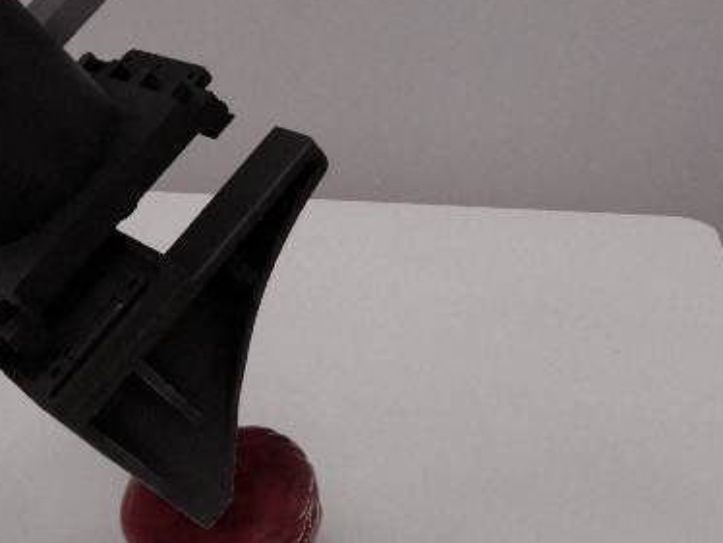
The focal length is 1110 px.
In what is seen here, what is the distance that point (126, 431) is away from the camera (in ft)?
1.01

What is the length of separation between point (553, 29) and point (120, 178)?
0.56 m

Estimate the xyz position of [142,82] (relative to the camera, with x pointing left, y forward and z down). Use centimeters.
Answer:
(6.3, 32.3, -5.4)

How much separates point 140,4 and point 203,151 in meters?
0.12

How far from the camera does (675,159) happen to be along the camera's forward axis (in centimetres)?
82.3

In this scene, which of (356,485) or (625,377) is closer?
(356,485)

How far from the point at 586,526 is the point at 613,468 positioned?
0.05m

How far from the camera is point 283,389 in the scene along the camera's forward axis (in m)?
0.57

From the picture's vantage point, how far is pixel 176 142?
30.4cm

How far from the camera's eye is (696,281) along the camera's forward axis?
701mm

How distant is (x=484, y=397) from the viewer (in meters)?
0.57

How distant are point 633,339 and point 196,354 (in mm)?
369

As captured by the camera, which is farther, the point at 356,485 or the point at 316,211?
the point at 316,211

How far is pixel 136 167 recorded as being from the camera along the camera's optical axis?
29.8 cm

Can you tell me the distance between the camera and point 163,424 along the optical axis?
317 millimetres

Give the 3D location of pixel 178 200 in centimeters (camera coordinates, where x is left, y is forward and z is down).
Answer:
(13.8, 84.4, -5.4)

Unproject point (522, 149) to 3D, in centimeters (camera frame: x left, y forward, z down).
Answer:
(-12.0, 83.7, -9.0)

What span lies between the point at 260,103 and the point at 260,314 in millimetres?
248

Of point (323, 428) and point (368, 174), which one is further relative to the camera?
point (368, 174)

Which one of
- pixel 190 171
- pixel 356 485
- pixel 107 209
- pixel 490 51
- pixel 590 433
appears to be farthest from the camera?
pixel 190 171

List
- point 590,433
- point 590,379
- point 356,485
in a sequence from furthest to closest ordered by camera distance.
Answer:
point 590,379 > point 590,433 > point 356,485

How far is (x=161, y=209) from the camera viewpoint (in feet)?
2.71

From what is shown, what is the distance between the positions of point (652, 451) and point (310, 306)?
0.23 m
